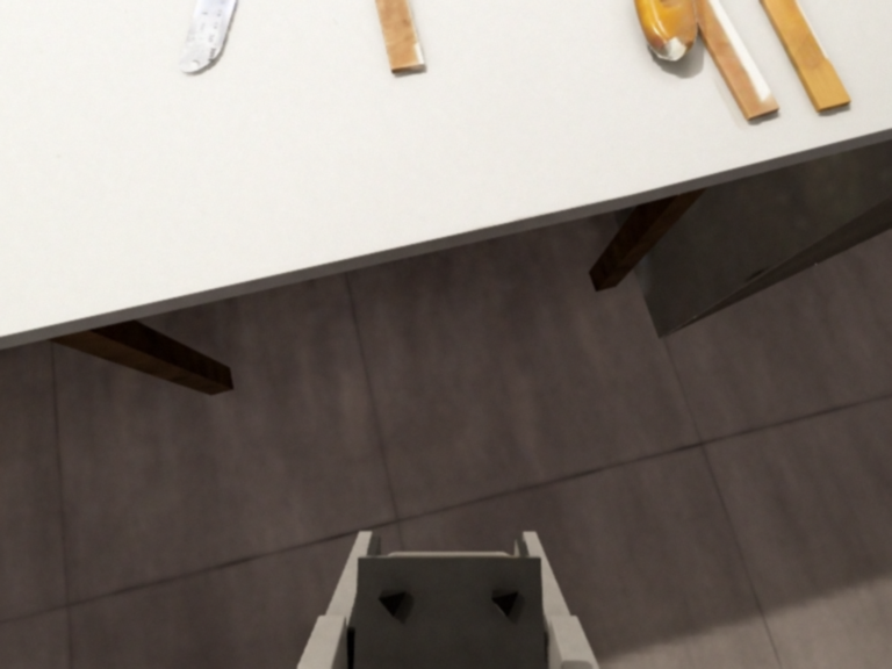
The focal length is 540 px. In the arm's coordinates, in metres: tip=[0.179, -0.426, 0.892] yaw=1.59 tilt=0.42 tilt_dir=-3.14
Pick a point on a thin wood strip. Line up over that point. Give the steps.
Thin wood strip: pixel (786, 12)
Going straight down, the gripper lands at: (443, 487)
Gap right in the image ≈ 0.223 m
Gap up in the image ≈ 0.319 m
Image right, in the arm's axes = (cos(yaw), sin(yaw)) = (cos(1.59), sin(1.59)) = (-0.019, 1.000)
Image up, in the arm's axes = (-sin(yaw), cos(yaw)) = (-1.000, -0.019)
Move = gap right × image right + gap up × image up = 0.223 × (-0.019, 1.000) + 0.319 × (-1.000, -0.019) = (-0.323, 0.217) m
Target = tip + move = (0.179, -0.426) + (-0.323, 0.217) = (-0.144, -0.209) m
Length of the move = √((-0.323)² + 0.217²) = 0.389 m
Lined up before the move (within 0.02 m)? 0.389 ≥ 0.02, so no
